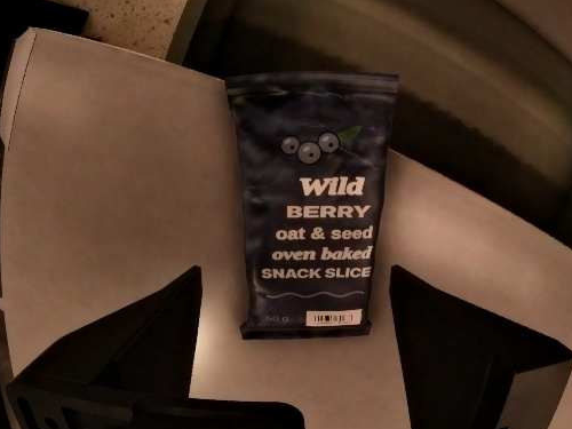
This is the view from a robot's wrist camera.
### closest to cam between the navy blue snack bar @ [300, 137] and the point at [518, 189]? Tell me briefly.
I'd say the navy blue snack bar @ [300, 137].

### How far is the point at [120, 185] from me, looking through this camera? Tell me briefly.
The point at [120, 185] sits about 15.5 cm away.

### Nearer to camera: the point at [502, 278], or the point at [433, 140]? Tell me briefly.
Going with the point at [502, 278].

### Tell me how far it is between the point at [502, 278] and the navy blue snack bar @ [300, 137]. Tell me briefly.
They're about 14.2 cm apart.

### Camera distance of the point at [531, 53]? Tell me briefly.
It's 33.4 cm away.

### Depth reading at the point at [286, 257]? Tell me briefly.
About 15.2 cm from the camera.

